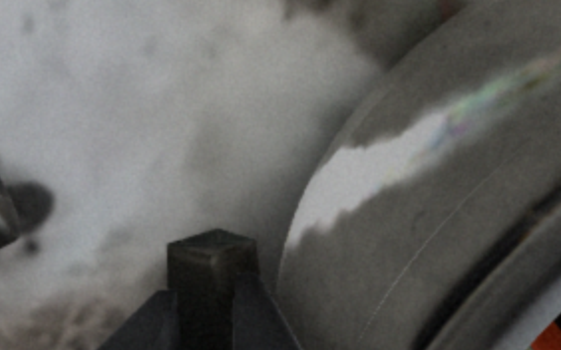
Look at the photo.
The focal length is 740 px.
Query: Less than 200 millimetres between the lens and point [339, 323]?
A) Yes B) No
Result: A) Yes
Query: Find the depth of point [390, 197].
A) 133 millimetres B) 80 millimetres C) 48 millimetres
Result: B) 80 millimetres
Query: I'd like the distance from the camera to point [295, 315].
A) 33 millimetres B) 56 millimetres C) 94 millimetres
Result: C) 94 millimetres
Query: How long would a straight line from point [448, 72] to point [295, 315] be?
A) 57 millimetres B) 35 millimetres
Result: B) 35 millimetres
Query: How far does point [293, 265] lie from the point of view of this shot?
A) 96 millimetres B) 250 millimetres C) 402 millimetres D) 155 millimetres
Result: A) 96 millimetres
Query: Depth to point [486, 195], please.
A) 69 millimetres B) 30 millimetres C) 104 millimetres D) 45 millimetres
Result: A) 69 millimetres
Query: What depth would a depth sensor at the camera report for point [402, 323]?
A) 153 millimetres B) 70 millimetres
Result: B) 70 millimetres
